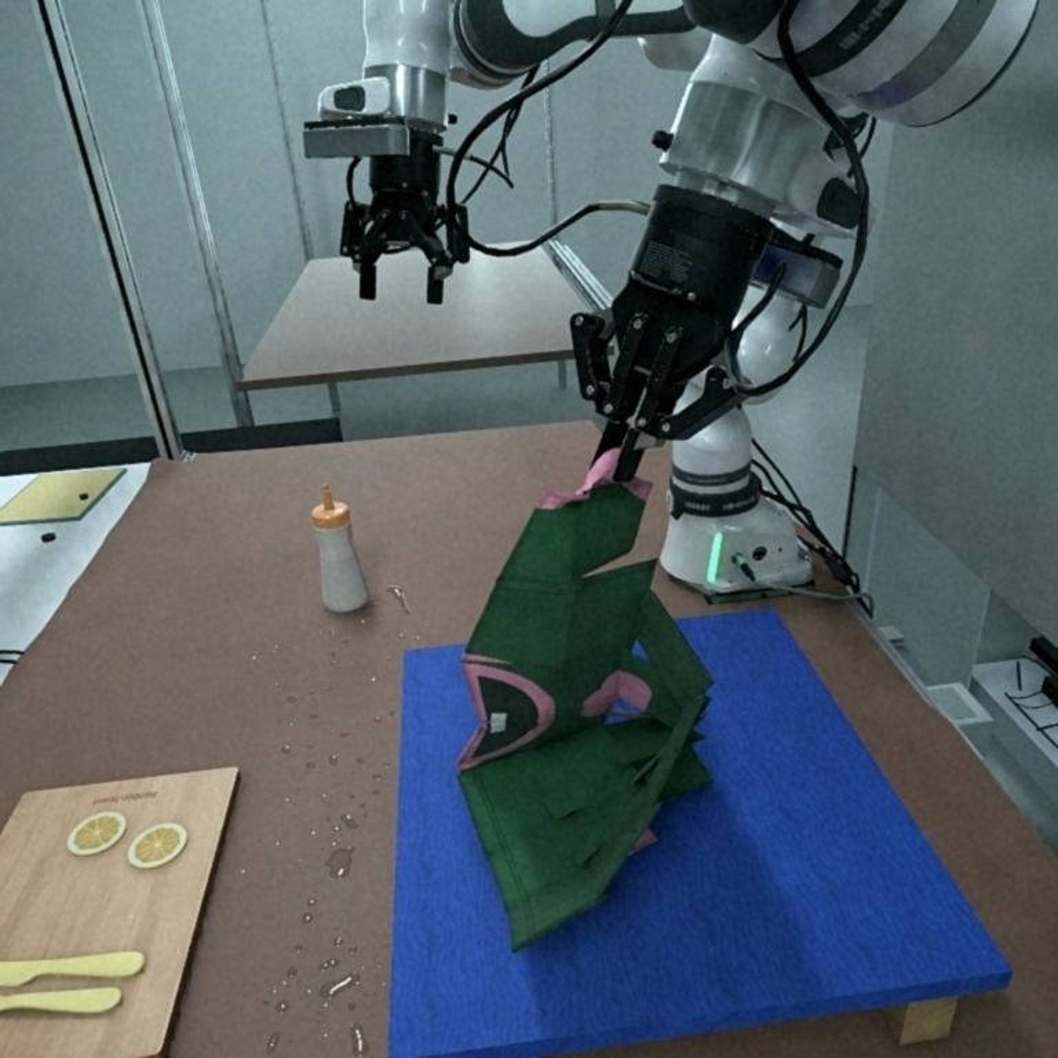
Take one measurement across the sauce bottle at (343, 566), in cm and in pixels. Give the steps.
Actual size ~ 5.9 cm
Edge pixels: (320, 571), (360, 563)
Apparent size = sqrt((360 - 320)**2 + (571 - 563)**2) = 41 px
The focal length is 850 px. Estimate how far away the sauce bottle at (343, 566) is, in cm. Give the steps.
Depth = focal length * actual size / apparent size = 850 * 5.9 / 41 = 122.3 cm
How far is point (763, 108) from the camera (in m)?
0.466
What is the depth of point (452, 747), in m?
0.854
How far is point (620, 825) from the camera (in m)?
0.641
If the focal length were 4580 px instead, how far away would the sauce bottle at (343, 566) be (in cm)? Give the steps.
Depth = focal length * actual size / apparent size = 4580 * 5.9 / 41 = 659.1 cm
